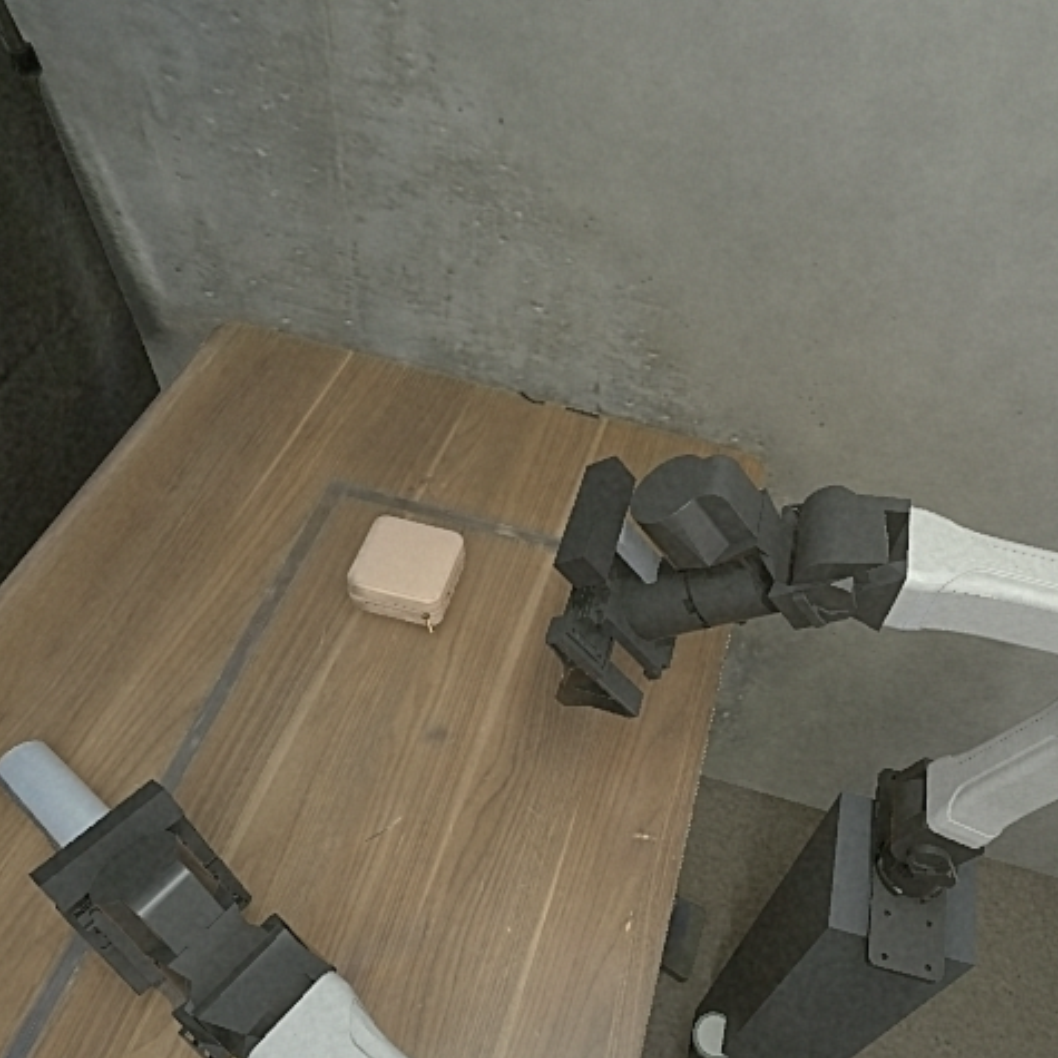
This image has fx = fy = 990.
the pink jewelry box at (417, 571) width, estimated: 105 millimeters
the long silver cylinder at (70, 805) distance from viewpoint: 822 millimeters
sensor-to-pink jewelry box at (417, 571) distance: 1032 millimeters
